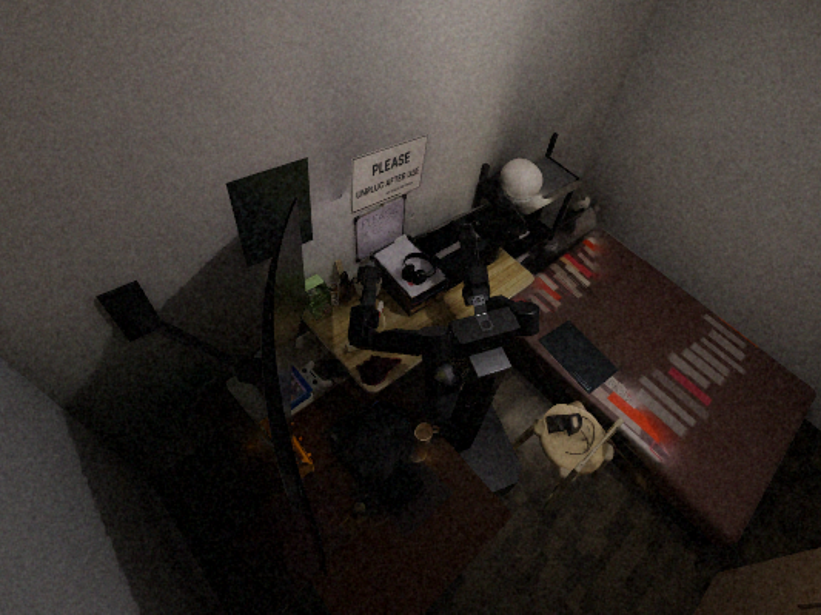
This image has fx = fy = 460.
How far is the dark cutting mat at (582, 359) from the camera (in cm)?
282.3
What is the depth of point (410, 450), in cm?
198.8
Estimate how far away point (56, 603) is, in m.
0.841
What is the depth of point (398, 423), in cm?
207.5
